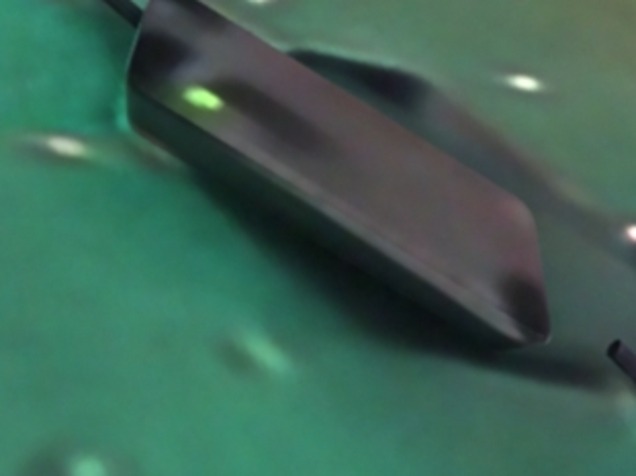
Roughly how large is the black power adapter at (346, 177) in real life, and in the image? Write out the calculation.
Physical span ≈ 14.3 cm
Opposite edges: (133, 45), (548, 302)
Apparent span = √((548 − 133)² + (302 − 45)²) = 488 px
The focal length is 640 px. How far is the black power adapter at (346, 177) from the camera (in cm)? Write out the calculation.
Depth = focal length × physical span / apparent span = 640 × 14.3 / 488 = 18.8 cm
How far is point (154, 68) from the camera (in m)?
0.178
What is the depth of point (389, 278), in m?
0.208
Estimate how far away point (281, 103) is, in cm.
18.9
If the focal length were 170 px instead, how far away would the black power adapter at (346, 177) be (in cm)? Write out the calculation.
Depth = focal length × physical span / apparent span = 170 × 14.3 / 488 = 5.0 cm
